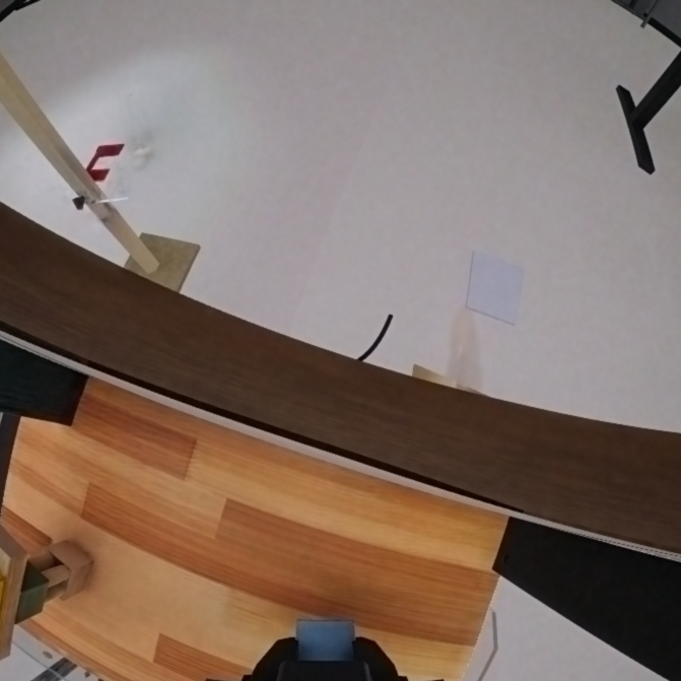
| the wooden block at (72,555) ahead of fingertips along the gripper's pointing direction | 5.1 centimeters. |
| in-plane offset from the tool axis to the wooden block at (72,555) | Left by 18.3 centimeters, then up by 2.1 centimeters. |
